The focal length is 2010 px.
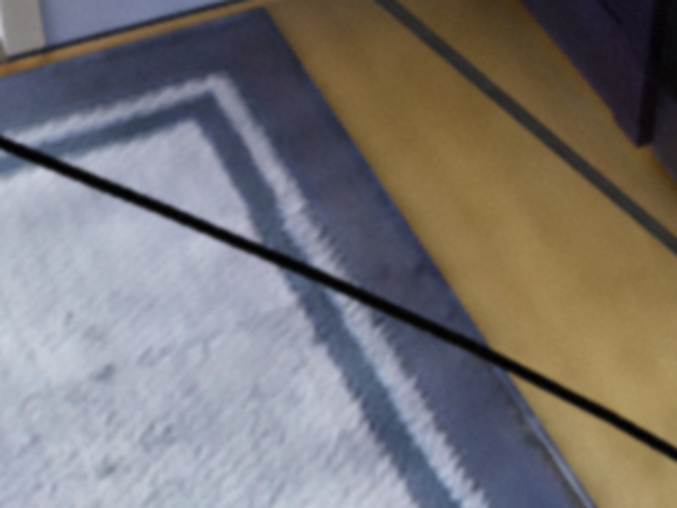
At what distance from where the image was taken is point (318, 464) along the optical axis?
1.580 m

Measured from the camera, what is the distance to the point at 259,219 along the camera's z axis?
69.86 inches

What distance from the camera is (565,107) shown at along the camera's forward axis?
6.188 ft

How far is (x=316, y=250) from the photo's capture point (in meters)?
1.747

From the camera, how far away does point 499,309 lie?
1.703 metres

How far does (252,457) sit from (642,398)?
0.321 meters

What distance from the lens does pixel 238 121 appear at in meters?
1.867

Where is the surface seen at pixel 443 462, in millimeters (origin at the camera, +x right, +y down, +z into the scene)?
(82, 163, 1579)

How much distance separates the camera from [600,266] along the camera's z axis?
173.7 cm

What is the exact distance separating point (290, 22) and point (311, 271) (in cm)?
148.3

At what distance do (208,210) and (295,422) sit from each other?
25.6cm

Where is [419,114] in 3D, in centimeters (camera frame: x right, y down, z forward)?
(7.6, -13.1, 188.1)

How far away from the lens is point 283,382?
5.385 ft

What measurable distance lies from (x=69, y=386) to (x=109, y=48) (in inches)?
16.77

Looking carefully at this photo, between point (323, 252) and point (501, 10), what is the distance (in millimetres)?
384

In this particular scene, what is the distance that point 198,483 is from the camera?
1.570 meters

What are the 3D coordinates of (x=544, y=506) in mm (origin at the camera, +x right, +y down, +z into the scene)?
(158, 195, 1546)
